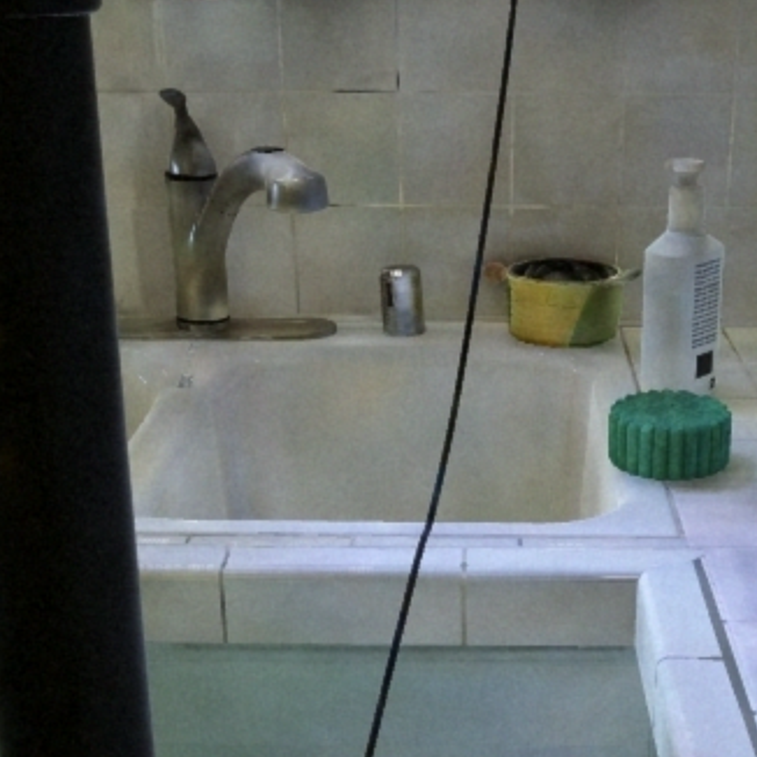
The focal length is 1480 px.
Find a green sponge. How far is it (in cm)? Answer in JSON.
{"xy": [697, 435], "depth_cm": 109.6}
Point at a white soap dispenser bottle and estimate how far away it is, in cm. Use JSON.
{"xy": [686, 314], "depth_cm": 124.8}
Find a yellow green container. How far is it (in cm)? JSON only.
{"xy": [597, 319], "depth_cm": 141.1}
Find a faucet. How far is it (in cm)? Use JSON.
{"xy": [200, 249], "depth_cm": 140.6}
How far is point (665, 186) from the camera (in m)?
1.470
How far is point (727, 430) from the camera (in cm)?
112.3
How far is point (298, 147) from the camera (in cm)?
145.5
